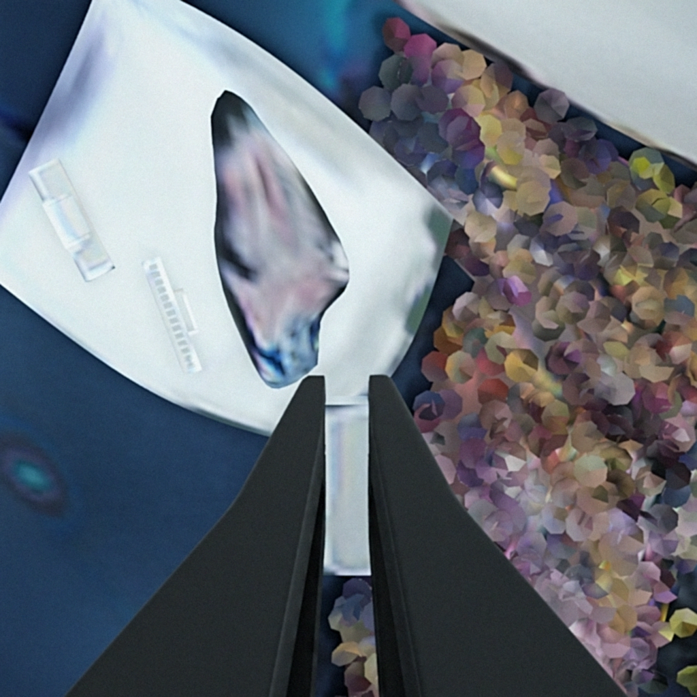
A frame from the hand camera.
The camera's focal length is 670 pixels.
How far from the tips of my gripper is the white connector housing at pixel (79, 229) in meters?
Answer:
0.092
